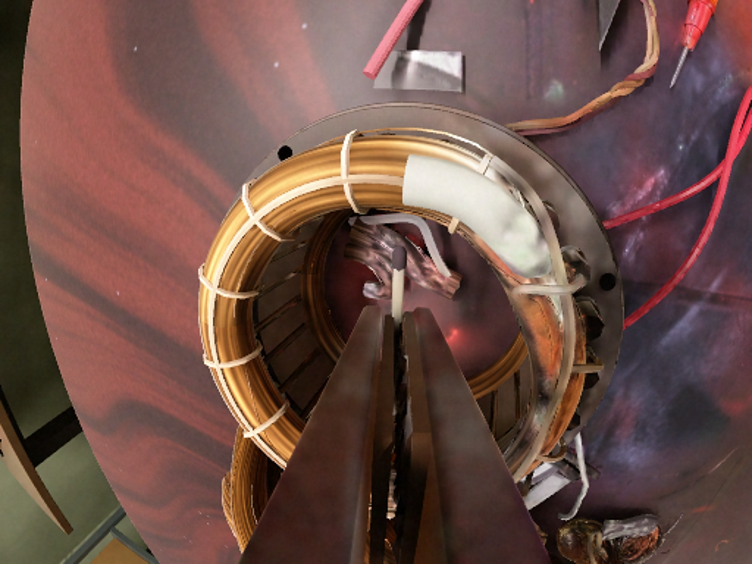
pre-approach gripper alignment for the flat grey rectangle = 0.015 metres to the right; 0.076 metres up
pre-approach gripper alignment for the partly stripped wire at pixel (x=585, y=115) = 0.059 metres to the right; 0.066 metres up
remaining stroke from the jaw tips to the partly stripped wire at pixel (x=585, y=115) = 0.030 metres
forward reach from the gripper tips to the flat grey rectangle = 0.039 metres
